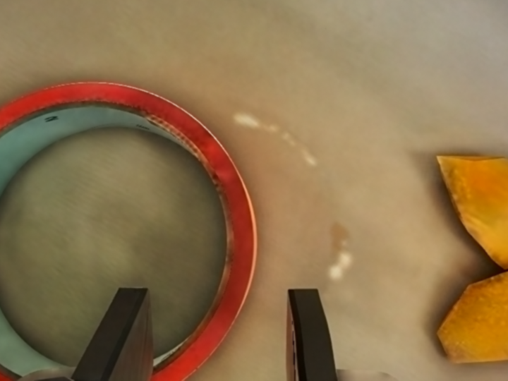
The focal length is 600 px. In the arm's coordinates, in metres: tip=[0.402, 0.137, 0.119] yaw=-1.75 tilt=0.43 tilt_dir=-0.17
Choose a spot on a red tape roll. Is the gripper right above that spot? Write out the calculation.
Red tape roll: pixel (127, 104)
Going straight down, the gripper lands at: (226, 314)
Gap right in the picture ≈ -0.029 m
Gap up in the picture ≈ 0.059 m
Picture right, in the arm's axes = (cos(yaw), sin(yaw)) = (cos(-1.75), sin(-1.75)) = (-0.178, -0.984)
Picture up, in the arm's axes = (-sin(yaw), cos(yaw)) = (0.984, -0.178)
Move = gap right × picture right + gap up × picture up = -0.029 × (-0.178, -0.984) + 0.059 × (0.984, -0.178) = (0.063, 0.018) m
Target = tip + move = (0.402, 0.137) + (0.063, 0.018) = (0.465, 0.155) m
Distance to move = √(0.063² + 0.018²) = 0.066 m
Lined up (within 0.02 m)? 0.066 ≥ 0.02, so no
